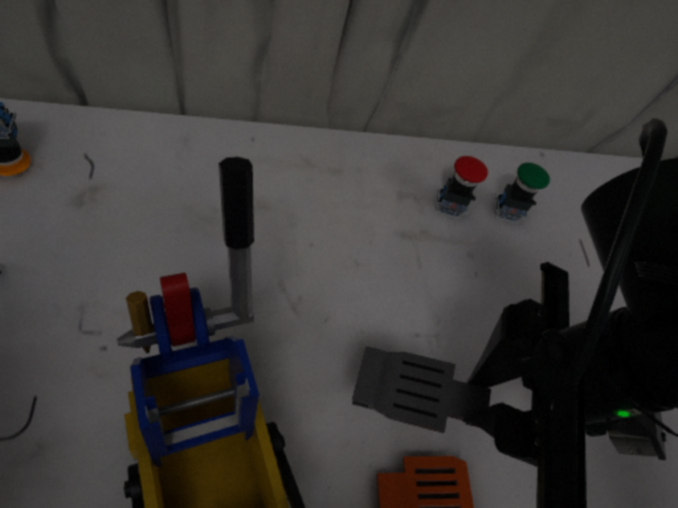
Q1. Tell me the distance from the viewpoint to the orange slotted plate near (404, 482).
A1. 0.435 meters

Q2. Tell me the distance from the viewpoint to the green button near (531, 179).
A2. 0.603 meters

Q3. Tell me the distance from the viewpoint to the spot at (241, 103).
A3. 0.669 meters

Q4. Tell me the distance from the viewpoint to the red button near (474, 173).
A4. 0.588 meters

